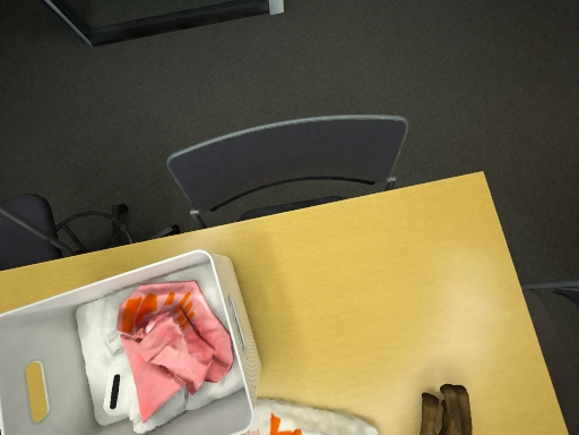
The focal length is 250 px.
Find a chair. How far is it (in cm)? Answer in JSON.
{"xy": [343, 147], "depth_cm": 53.6}
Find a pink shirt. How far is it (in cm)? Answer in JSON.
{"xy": [183, 332], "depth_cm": 47.1}
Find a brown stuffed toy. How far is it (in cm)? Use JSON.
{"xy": [456, 393], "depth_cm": 47.8}
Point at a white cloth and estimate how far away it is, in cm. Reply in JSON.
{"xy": [100, 347], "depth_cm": 53.3}
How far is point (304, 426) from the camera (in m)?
0.490
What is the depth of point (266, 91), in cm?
172.5
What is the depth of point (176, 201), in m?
1.632
